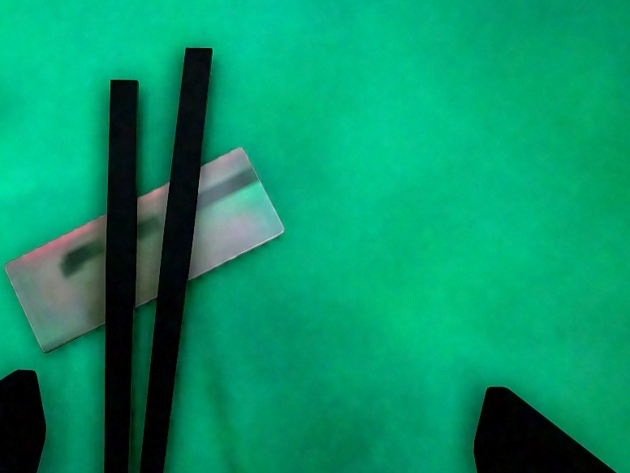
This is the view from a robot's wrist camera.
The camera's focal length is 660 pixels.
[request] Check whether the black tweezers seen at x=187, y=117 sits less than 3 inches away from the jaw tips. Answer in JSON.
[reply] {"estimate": true}
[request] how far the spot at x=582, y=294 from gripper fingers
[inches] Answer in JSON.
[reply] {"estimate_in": 2.5}
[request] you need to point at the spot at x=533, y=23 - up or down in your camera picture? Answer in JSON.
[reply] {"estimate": "up"}
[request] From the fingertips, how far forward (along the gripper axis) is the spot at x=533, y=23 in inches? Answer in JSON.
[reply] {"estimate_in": 2.1}
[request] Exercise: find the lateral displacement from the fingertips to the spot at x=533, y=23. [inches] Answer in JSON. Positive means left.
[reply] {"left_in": -2.0}
